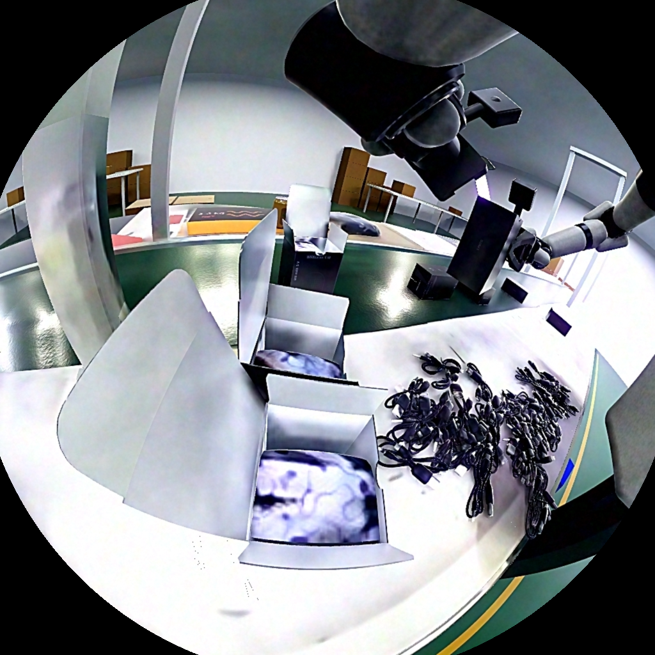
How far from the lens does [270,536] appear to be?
0.067 metres

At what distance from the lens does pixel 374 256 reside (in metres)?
0.686

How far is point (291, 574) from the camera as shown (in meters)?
0.115

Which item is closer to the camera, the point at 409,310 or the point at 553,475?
the point at 553,475

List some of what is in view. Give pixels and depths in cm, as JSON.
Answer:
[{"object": "black box", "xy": [482, 240], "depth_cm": 24.6}, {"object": "printed carton", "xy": [223, 222], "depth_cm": 65.5}, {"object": "bagged gadget", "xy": [286, 492], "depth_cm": 8.4}]

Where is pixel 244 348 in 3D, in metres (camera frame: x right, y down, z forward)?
(-0.038, 0.010, 0.106)

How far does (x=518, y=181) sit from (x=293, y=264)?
0.378 m

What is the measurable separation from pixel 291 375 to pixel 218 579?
0.181 metres

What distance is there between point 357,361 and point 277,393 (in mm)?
225

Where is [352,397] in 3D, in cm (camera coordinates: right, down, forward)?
(1.1, 3.2, 10.6)

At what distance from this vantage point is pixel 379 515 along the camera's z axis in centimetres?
8.2

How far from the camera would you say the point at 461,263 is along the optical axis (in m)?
0.279

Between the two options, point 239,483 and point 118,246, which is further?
point 118,246

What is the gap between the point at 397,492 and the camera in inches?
7.37

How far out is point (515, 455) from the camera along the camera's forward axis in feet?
0.726

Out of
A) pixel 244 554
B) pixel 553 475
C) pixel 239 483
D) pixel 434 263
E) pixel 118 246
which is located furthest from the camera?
pixel 434 263

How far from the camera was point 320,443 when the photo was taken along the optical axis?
141 mm

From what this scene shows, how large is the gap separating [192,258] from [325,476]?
520 mm
